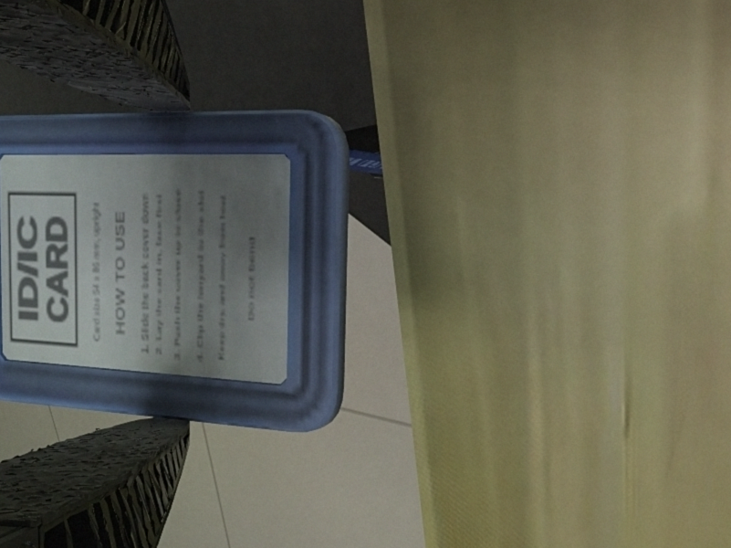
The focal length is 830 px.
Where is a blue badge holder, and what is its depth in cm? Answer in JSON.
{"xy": [136, 259], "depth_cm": 19.0}
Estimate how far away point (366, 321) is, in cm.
132.9
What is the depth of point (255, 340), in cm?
18.2
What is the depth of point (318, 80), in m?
0.519
